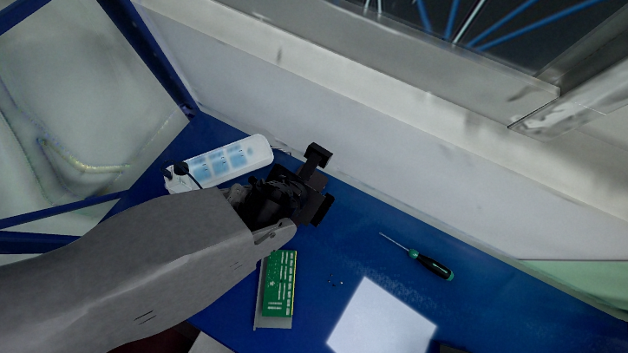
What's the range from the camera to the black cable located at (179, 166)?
Around 34.4 centimetres
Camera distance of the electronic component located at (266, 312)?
Around 39.0 centimetres
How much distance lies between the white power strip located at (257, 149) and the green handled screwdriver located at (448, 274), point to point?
Around 48.8 centimetres
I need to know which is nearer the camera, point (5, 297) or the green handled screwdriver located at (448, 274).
Point (5, 297)
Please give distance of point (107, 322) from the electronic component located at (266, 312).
Around 29.6 centimetres
